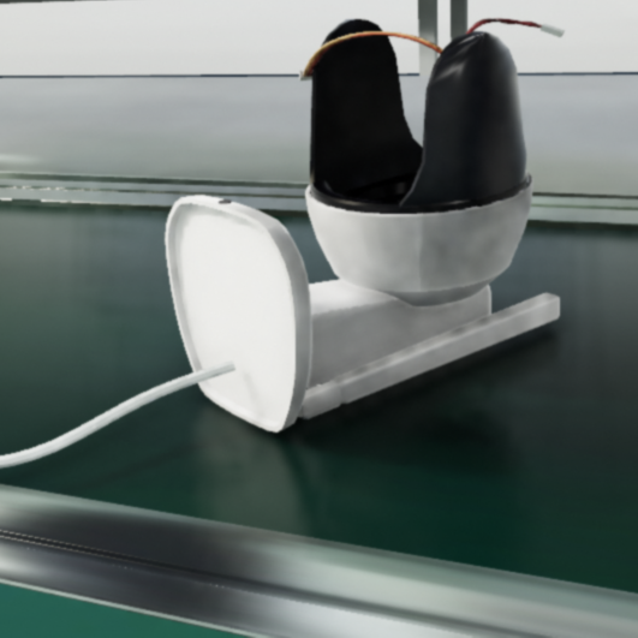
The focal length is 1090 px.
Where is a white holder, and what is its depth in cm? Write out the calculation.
Location: (325, 333)
Endpoints: (177, 319), (490, 288)
Size in pixels = √((490 − 177)² + (319 − 288)²) = 315 px
Real size ≈ 12.4 cm
Distance from the camera = focal length × real size ÷ size in pixels = 1090 × 12.4 ÷ 315 = 42.9 cm
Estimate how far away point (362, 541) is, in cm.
33.2
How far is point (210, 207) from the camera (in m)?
0.387
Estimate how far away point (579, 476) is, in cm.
35.6
